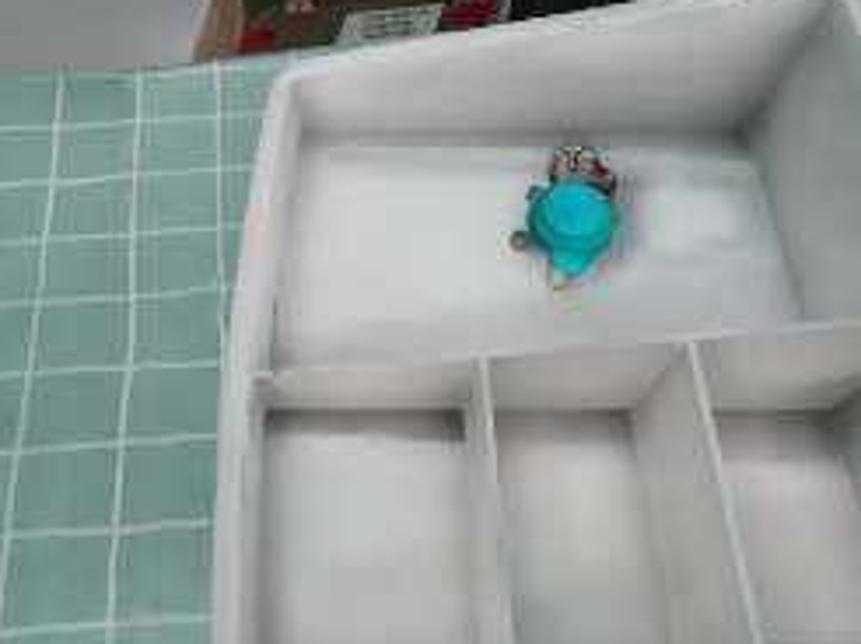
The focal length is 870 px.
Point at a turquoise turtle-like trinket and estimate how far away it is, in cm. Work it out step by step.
Position in the image: (565, 243)
Edge pixels: (539, 185), (605, 251)
Size in the image = √((605 − 539)² + (251 − 185)²) = 93 px
Real size ≈ 2.5 cm
Distance = focal length × real size / size in the image = 870 × 2.5 / 93 = 23.4 cm
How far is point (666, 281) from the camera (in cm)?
23.3
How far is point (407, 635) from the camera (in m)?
0.190
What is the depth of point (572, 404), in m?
0.213
